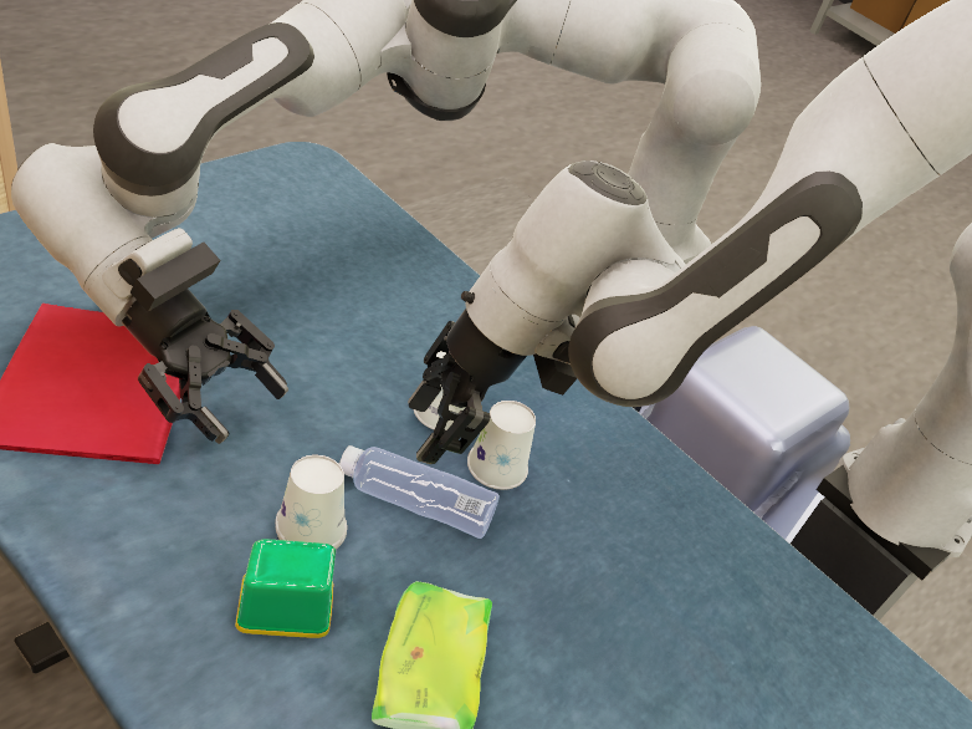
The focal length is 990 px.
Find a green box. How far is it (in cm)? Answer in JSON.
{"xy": [287, 585], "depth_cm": 93.8}
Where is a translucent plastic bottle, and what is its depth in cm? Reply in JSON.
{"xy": [424, 489], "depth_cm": 108.3}
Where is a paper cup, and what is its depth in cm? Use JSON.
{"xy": [510, 441], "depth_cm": 112.5}
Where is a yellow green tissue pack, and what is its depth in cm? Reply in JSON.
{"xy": [434, 686], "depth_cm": 93.5}
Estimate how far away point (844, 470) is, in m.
1.293
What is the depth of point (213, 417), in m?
1.016
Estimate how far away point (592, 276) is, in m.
0.880
